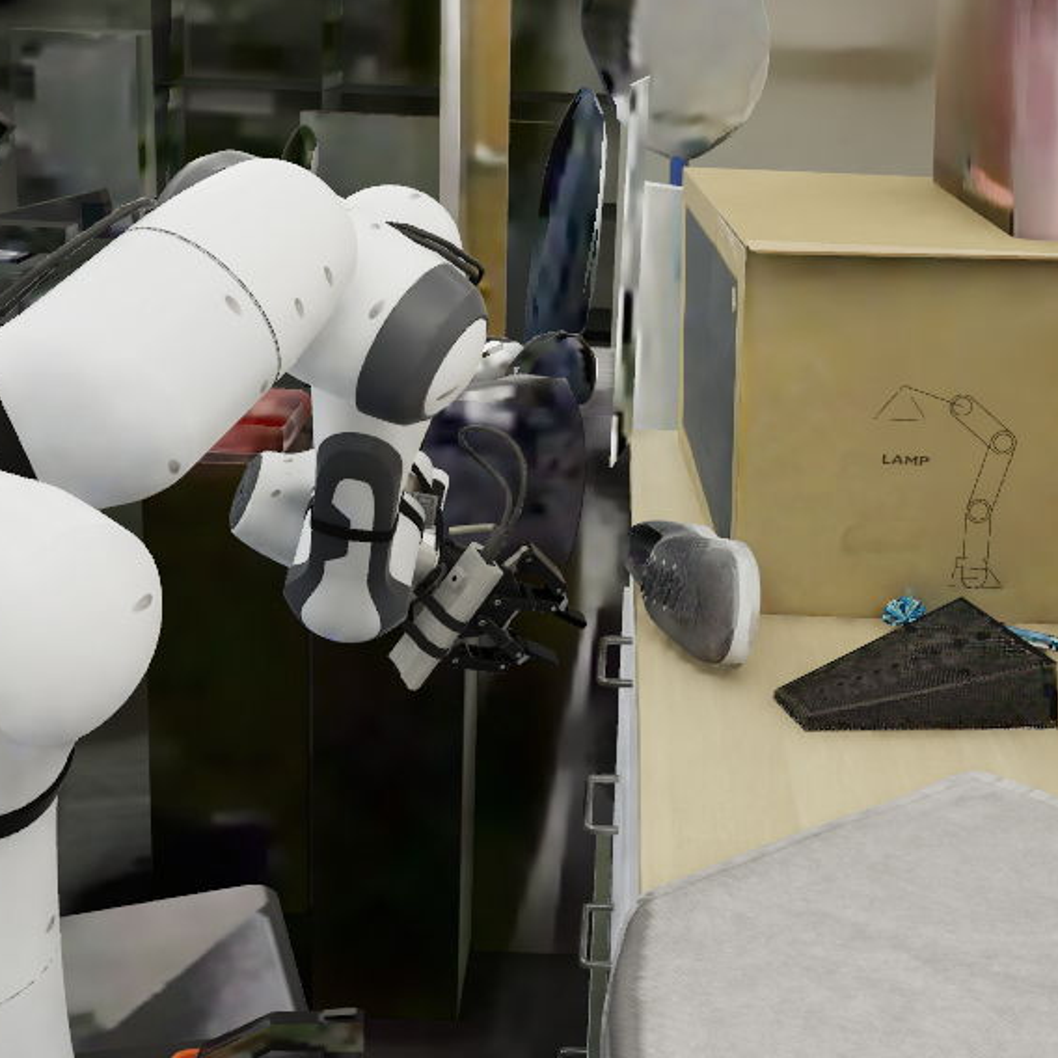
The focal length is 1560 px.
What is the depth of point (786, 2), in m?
2.99
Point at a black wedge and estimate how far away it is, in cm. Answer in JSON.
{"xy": [922, 669], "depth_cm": 119.6}
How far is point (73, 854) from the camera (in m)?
2.55
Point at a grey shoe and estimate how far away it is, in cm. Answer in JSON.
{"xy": [691, 570], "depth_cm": 124.9}
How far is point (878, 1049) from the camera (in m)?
0.81
